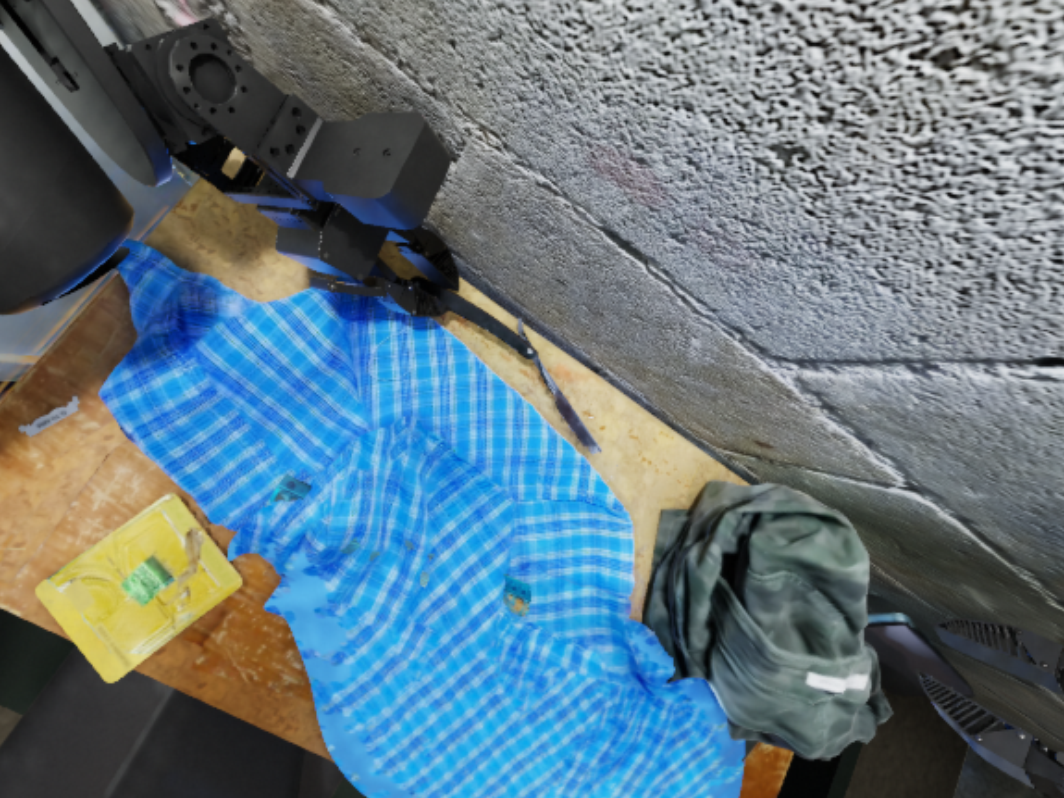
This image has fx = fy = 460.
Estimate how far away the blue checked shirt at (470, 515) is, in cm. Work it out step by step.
Actual size ≈ 30.9 cm
Opposite edges: (291, 631), (575, 448)
Size in pixels = √((575 − 291)² + (631 − 448)²) = 338 px
Depth = focal length × actual size / size in pixels = 460 × 30.9 / 338 = 42.1 cm
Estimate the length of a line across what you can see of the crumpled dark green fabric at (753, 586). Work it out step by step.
Actual size ≈ 24.2 cm
Opposite edges: (738, 485), (779, 747)
Size in pixels = √((779 − 738)² + (747 − 485)²) = 265 px
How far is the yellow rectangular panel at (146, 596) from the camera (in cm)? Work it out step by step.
Actual size ≈ 10.0 cm
Opposite edges: (102, 539), (175, 634)
Size in pixels = √((175 − 102)² + (634 − 539)²) = 120 px
Depth = focal length × actual size / size in pixels = 460 × 10.0 / 120 = 38.3 cm
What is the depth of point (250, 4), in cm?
27.8
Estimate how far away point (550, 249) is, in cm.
33.6
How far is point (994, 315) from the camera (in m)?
0.175
